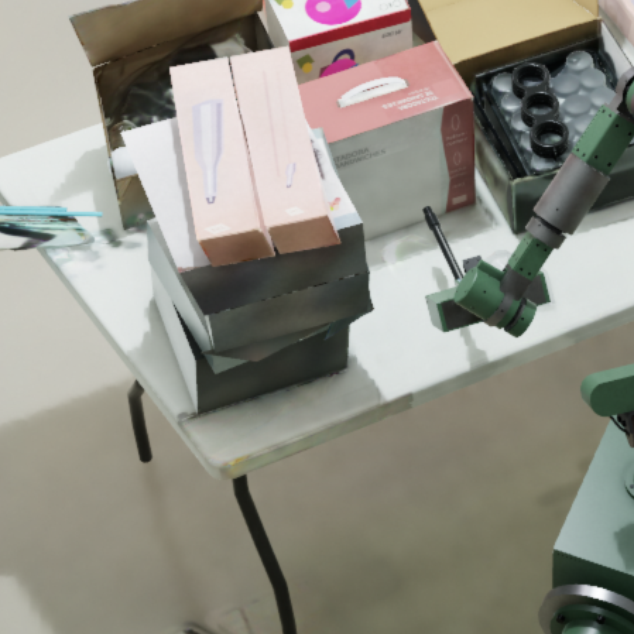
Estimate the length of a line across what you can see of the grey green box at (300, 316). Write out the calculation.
Physical size ≈ 22.1 cm
Edges: (212, 344), (368, 296)
Size in pixels = √((368 − 212)² + (344 − 296)²) = 163 px
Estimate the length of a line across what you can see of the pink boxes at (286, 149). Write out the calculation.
Physical size ≈ 8.1 cm
Edges: (251, 159), (310, 143)
Size in pixels = √((310 − 251)² + (159 − 143)²) = 61 px
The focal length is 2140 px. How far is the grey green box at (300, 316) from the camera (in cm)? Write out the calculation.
Distance = focal length × physical size ÷ size in pixels = 2140 × 22.1 ÷ 163 = 290.1 cm
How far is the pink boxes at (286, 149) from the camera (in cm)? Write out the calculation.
Distance = focal length × physical size ÷ size in pixels = 2140 × 8.1 ÷ 61 = 284.2 cm
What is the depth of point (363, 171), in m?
3.179
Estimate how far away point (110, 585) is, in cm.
373.7
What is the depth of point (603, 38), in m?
3.389
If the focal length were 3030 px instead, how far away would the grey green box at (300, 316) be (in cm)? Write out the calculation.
Distance = focal length × physical size ÷ size in pixels = 3030 × 22.1 ÷ 163 = 410.8 cm
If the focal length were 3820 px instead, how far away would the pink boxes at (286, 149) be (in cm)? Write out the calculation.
Distance = focal length × physical size ÷ size in pixels = 3820 × 8.1 ÷ 61 = 507.2 cm
